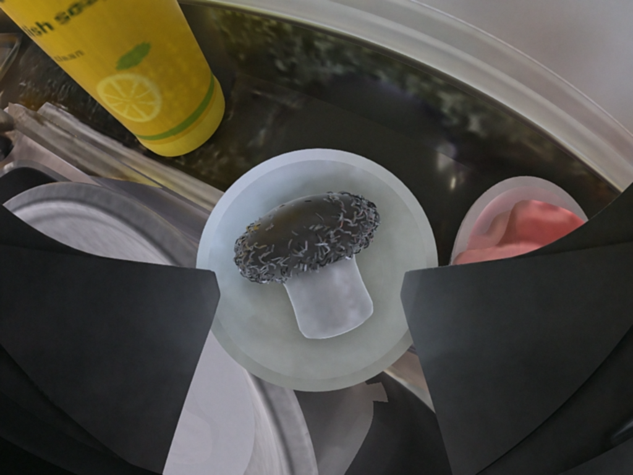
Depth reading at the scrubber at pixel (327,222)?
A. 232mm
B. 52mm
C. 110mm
C. 110mm
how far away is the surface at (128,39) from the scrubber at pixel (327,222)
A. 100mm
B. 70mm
A. 100mm
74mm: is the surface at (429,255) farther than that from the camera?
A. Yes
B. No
A. Yes
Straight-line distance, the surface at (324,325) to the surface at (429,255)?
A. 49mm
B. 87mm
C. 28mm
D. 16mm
A. 49mm
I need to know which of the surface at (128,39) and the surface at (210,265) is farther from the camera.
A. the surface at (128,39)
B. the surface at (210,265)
B. the surface at (210,265)
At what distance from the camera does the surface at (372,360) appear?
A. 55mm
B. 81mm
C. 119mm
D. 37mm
C. 119mm
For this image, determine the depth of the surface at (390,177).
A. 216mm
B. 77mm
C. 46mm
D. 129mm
D. 129mm
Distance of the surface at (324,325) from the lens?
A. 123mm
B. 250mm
A. 123mm
